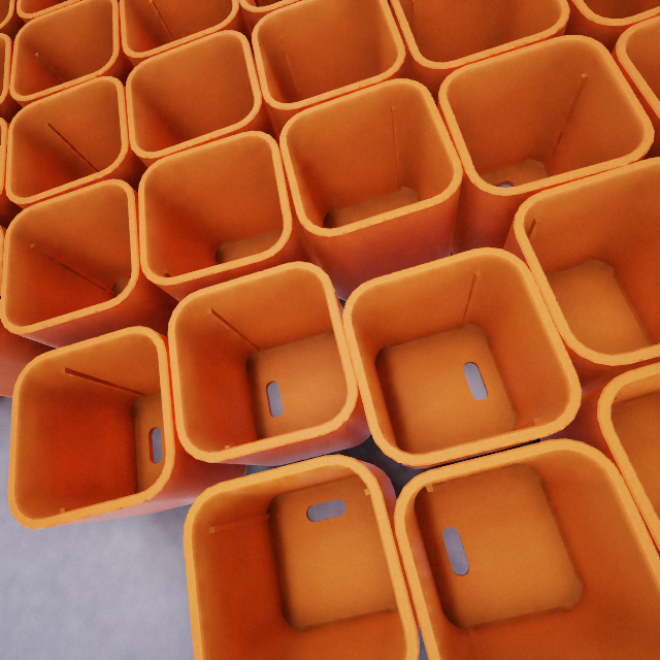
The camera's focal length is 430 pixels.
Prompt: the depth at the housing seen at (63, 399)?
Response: 3.6 in

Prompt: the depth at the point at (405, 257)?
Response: 3.7 in

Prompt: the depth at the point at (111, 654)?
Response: 3.8 in

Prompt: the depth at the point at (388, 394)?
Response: 4.0 in

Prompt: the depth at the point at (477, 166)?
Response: 4.4 in

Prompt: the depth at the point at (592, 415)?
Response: 2.5 in

